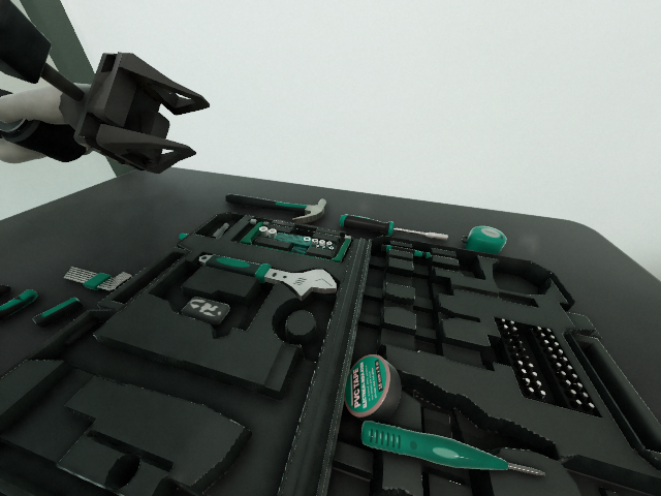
<question>Give the depth of the adjustable wrench at (x=305, y=279) relative to the camera. (Unit: cm) Number only.</question>
<answer>29.9</answer>
<question>Please report the distance between the lens and the large green black screwdriver at (x=346, y=218). (Unit: cm) Number only.</question>
<answer>44.5</answer>
<question>How far are the green voltage tester pen at (x=436, y=454) and the large green black screwdriver at (x=346, y=218) from each other, in cm? Number only.</question>
<answer>35.2</answer>
